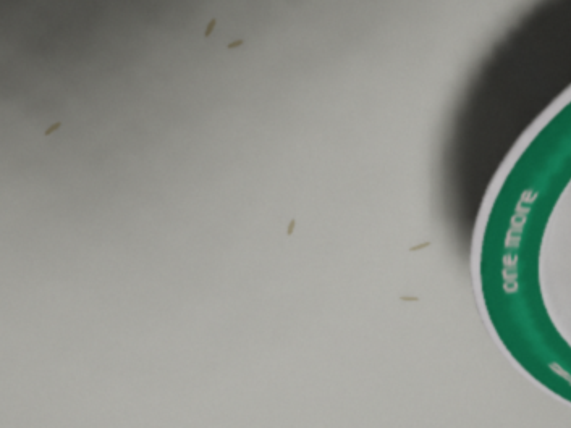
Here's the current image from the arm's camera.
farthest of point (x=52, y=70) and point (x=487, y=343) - point (x=487, y=343)
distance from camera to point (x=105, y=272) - 15.7 inches
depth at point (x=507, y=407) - 17.5 inches
